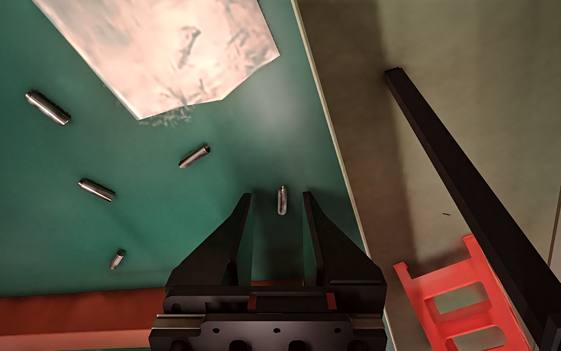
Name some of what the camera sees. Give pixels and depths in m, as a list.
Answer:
- red plastic stool [431, 321]: 1.212 m
- small metal cylinder [280, 200]: 0.205 m

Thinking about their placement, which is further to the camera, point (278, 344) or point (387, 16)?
point (387, 16)

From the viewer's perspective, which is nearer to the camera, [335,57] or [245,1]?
[245,1]

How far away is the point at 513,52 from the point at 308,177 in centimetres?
95.0

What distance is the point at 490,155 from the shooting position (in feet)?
3.512

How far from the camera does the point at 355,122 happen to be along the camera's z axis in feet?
3.296

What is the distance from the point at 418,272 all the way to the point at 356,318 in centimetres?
150.5

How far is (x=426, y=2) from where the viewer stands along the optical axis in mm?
801

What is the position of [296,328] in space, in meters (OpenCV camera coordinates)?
(0.005, 0.050, 0.109)

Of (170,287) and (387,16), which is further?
(387,16)

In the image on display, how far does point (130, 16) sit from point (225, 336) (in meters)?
0.135

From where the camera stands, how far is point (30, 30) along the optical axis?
0.494ft

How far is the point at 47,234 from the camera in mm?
236

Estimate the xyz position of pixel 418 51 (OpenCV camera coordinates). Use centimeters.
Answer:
(36.2, -32.5, 87.2)

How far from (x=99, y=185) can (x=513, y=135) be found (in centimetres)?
117.1

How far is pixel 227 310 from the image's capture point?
12.4 centimetres

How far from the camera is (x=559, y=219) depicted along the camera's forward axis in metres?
1.243

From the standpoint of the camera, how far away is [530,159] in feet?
3.534
